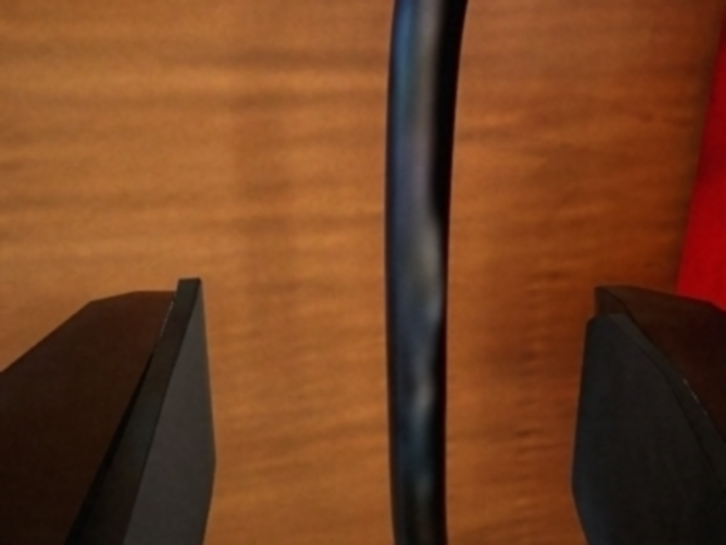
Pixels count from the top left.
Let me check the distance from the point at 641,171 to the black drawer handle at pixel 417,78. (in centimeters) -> 7.3cm
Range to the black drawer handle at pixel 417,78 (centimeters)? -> 8.1cm
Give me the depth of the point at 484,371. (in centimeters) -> 15.1cm
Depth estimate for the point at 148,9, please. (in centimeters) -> 11.6cm
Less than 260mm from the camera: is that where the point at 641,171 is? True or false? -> true
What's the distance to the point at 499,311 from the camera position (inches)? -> 5.8in
